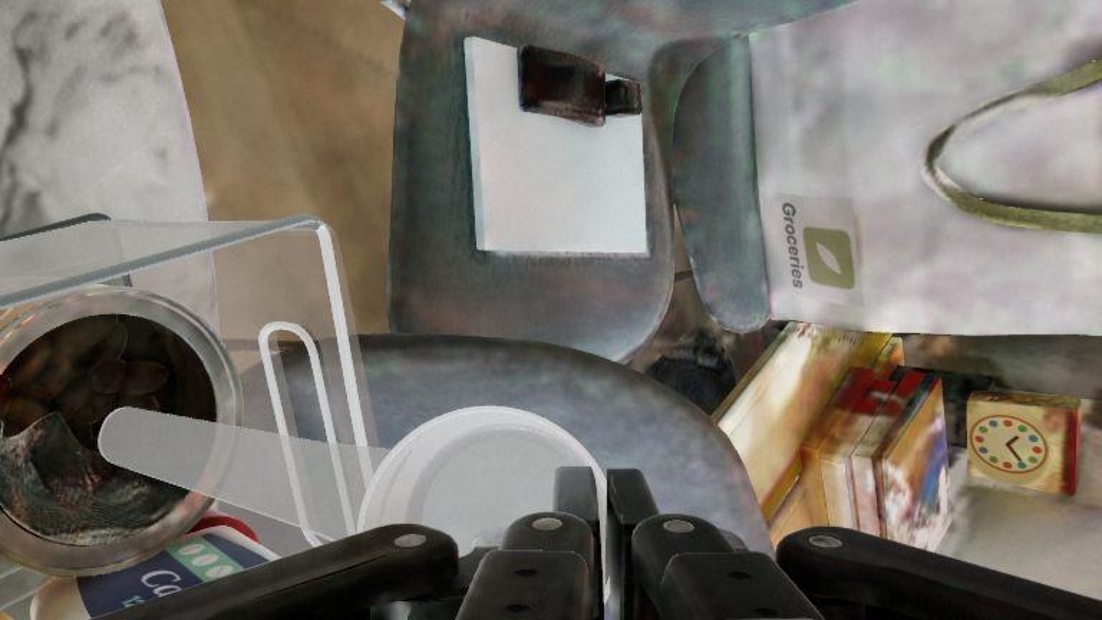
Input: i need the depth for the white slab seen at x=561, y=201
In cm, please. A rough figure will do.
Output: 96 cm.
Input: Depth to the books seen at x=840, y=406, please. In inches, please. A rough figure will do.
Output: That's 63 in.
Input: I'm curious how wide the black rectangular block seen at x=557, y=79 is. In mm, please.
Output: About 65 mm across.
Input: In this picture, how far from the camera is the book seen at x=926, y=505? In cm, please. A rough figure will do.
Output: I'd say 161 cm.
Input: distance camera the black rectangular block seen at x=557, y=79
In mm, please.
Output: Depth: 923 mm.
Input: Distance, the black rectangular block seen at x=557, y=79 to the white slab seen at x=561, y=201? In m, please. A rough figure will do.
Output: Roughly 0.13 m in a straight line.
